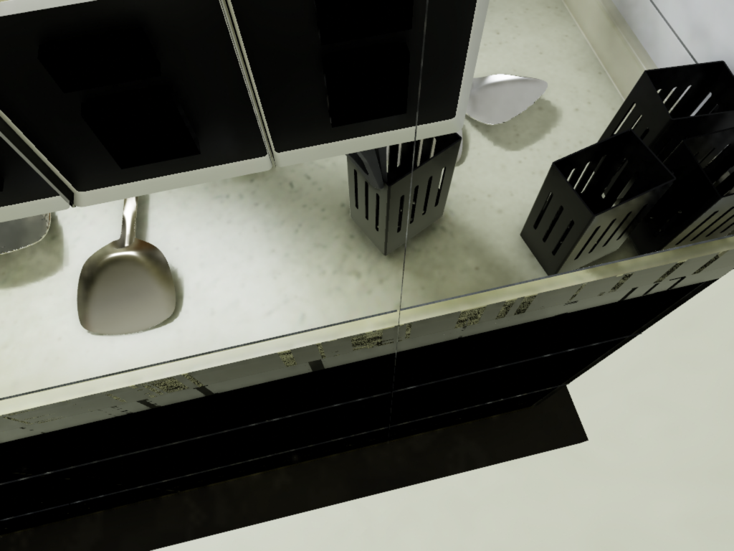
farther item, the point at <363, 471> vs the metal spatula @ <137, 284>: The point at <363, 471>
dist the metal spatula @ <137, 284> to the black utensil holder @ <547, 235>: 17 in
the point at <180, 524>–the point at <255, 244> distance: 35 in
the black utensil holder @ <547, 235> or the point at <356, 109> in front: The point at <356, 109>
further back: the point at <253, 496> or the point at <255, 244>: The point at <253, 496>
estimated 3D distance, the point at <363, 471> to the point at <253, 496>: 10 in
